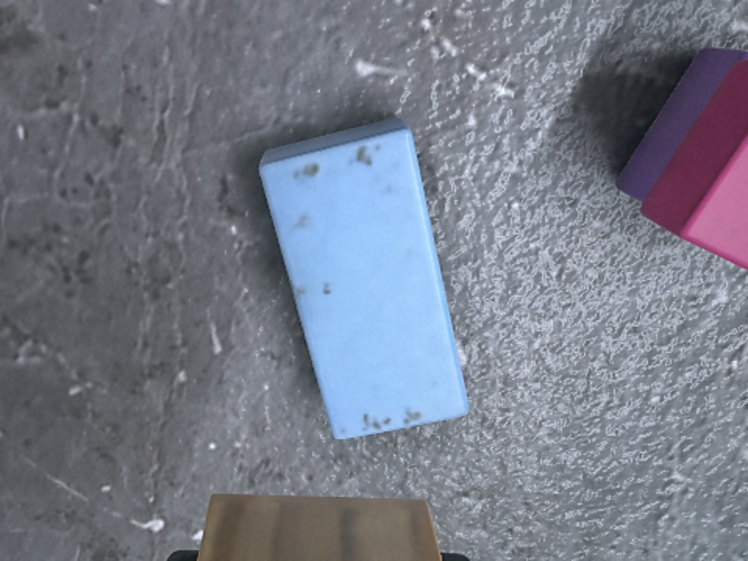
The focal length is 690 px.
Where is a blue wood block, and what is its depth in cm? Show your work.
Position in the image: (378, 349)
Edge pixels: (331, 134), (394, 429)
Apparent size = sqrt((394 - 331)**2 + (429 - 134)**2) = 302 px
Actual size ~ 6.2 cm
Distance = focal length * actual size / apparent size = 690 * 6.2 / 302 = 14.2 cm
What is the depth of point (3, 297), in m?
0.15
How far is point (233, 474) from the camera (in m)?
0.17
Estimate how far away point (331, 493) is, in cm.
16.6
